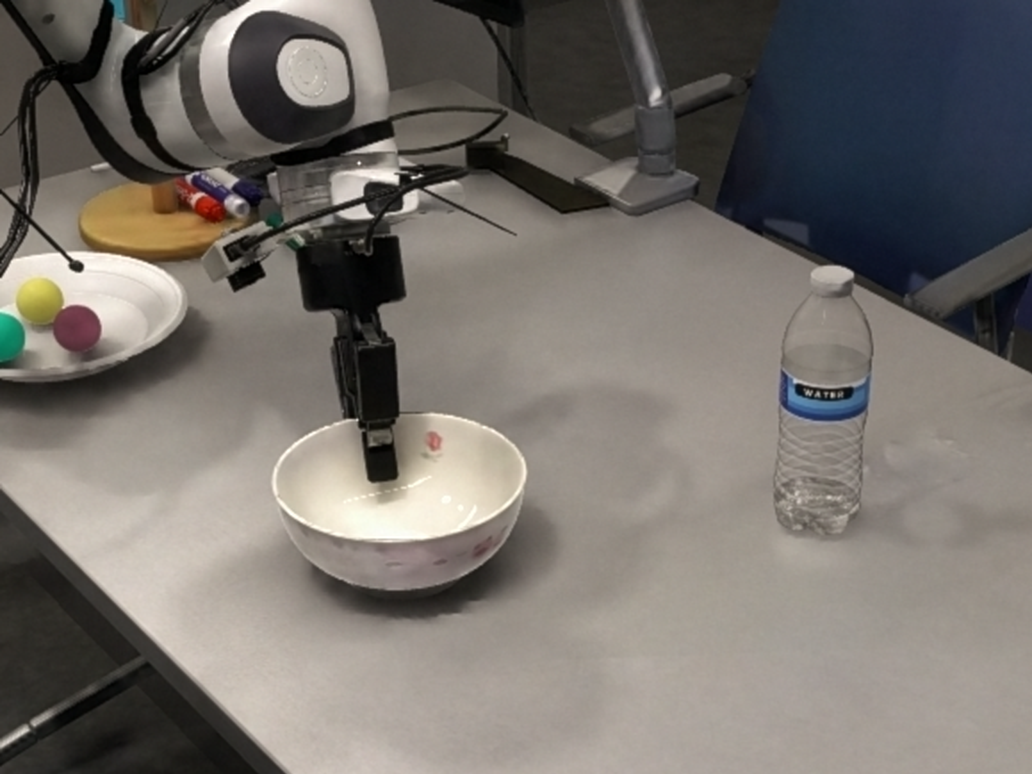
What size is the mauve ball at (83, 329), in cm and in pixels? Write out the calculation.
True size ≈ 4.0 cm
Edges: (52, 329), (101, 329)
Size in the image = 101 − 52 = 49 px
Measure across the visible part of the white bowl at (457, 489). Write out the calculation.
True size ≈ 17.5 cm
Edges: (278, 505), (520, 505)
Size in the image = 520 − 278 = 242 px
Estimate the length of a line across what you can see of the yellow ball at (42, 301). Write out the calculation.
True size ≈ 3.9 cm
Edges: (16, 301), (63, 301)
Size in the image = 63 − 16 = 47 px
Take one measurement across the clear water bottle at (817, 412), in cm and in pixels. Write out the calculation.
True size ≈ 6.1 cm
Edges: (779, 410), (865, 416)
Size in the image = √((865 − 779)² + (416 − 410)²) = 86 px
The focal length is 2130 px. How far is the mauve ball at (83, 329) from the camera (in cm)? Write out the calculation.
Distance from the camera = focal length × true size ÷ size in the image = 2130 × 4.0 ÷ 49 = 173.9 cm
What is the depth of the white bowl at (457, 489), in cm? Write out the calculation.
Distance from the camera = focal length × true size ÷ size in the image = 2130 × 17.5 ÷ 242 = 154.0 cm
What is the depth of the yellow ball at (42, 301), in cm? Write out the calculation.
Distance from the camera = focal length × true size ÷ size in the image = 2130 × 3.9 ÷ 47 = 176.7 cm
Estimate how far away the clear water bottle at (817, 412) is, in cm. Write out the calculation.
Distance from the camera = focal length × true size ÷ size in the image = 2130 × 6.1 ÷ 86 = 151.1 cm
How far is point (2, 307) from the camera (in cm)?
185.5
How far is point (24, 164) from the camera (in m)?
1.359
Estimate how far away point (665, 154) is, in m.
2.074
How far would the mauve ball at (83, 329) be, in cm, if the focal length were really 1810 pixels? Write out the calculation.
Distance from the camera = focal length × true size ÷ size in the image = 1810 × 4.0 ÷ 49 = 147.8 cm
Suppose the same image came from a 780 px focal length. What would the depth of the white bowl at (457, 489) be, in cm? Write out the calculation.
Distance from the camera = focal length × true size ÷ size in the image = 780 × 17.5 ÷ 242 = 56.4 cm
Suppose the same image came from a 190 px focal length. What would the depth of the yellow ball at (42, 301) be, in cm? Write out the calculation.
Distance from the camera = focal length × true size ÷ size in the image = 190 × 3.9 ÷ 47 = 15.8 cm
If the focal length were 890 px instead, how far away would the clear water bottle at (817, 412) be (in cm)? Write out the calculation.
Distance from the camera = focal length × true size ÷ size in the image = 890 × 6.1 ÷ 86 = 63.1 cm
